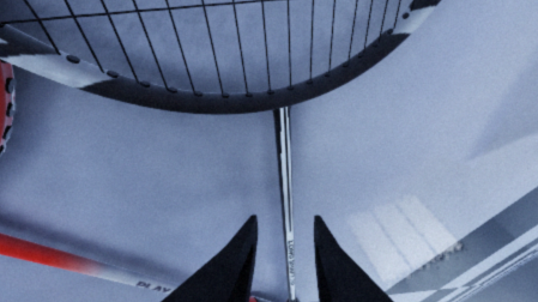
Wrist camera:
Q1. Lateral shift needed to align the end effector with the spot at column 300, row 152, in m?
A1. right: 0.009

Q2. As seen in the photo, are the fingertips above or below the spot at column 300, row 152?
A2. below

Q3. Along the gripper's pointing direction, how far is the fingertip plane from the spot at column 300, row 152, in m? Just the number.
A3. 0.028

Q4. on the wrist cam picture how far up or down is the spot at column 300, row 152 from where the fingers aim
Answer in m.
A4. up: 0.030

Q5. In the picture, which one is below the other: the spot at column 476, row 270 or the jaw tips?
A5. the spot at column 476, row 270

